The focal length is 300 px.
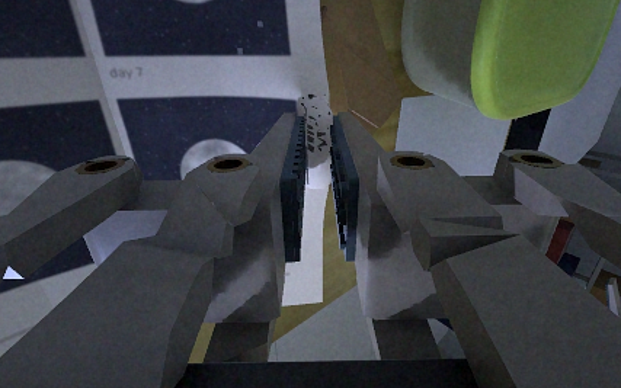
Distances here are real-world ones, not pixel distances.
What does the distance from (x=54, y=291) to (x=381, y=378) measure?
5.79 inches

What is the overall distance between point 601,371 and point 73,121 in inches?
5.36

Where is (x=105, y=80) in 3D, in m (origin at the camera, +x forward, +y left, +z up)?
(0.104, 0.071, 0.040)

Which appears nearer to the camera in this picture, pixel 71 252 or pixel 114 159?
pixel 114 159

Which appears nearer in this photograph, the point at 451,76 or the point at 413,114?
the point at 451,76

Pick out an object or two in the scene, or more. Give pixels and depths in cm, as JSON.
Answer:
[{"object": "green lid storage box", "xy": [445, 66], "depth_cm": 19.4}]

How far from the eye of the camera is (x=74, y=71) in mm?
100

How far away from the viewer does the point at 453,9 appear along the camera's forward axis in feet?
0.576

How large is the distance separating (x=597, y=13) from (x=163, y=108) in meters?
0.426

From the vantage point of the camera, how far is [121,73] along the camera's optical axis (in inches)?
4.10

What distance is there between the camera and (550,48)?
0.765ft

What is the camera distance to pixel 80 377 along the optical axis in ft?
0.055

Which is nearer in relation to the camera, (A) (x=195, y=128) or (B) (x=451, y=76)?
(A) (x=195, y=128)

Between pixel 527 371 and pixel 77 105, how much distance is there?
0.133 meters

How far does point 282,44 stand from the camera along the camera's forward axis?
0.103 m

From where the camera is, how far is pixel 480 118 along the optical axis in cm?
36.5

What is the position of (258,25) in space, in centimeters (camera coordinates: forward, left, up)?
(10.3, 1.8, 5.9)

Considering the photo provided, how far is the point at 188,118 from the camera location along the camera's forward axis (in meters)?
0.113
